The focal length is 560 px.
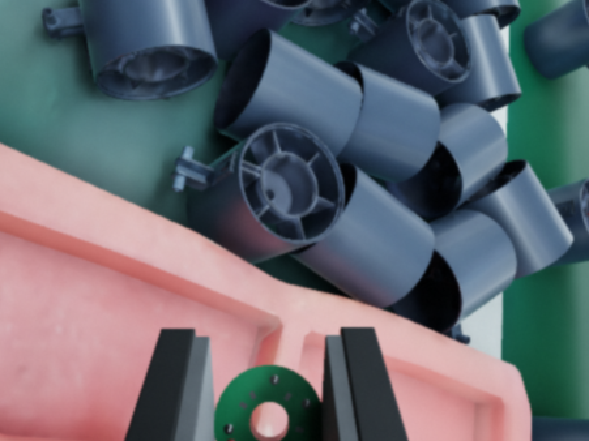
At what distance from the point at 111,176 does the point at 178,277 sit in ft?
0.197

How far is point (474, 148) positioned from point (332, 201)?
0.104 meters

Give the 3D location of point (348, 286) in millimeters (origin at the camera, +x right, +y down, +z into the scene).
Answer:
(25, 31, 267)

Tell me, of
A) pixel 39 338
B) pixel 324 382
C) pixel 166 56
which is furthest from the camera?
pixel 166 56

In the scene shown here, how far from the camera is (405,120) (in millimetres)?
282

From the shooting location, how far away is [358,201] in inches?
9.79

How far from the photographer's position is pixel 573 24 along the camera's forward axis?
437mm

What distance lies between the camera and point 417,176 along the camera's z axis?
35.3 cm

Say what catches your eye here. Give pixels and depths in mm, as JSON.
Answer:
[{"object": "grey fan housing", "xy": [247, 178], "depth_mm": 231}]

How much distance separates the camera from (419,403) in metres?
0.292

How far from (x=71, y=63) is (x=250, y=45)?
8.6 cm

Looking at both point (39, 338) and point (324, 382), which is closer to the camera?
point (324, 382)

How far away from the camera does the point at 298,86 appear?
24.7cm

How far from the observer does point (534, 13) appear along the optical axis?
1.632ft

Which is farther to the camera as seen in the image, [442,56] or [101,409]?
[442,56]

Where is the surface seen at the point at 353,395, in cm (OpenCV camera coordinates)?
(1.0, 2.9, 9.4)

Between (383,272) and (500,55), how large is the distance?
17.5cm

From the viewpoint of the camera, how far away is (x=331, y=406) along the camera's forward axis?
3.86 inches
